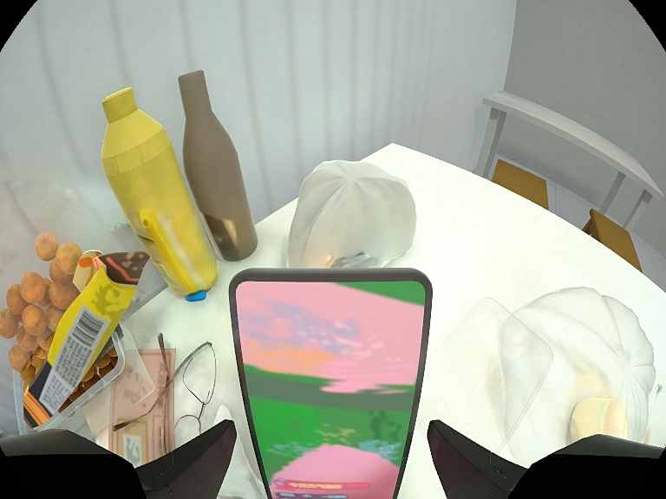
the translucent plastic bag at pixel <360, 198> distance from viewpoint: 9 in
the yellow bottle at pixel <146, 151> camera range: 6 in
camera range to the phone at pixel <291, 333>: 4 in
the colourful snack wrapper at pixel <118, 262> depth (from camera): 6 in
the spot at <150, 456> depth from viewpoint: 6 in
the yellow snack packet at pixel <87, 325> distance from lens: 5 in
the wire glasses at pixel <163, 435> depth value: 6 in
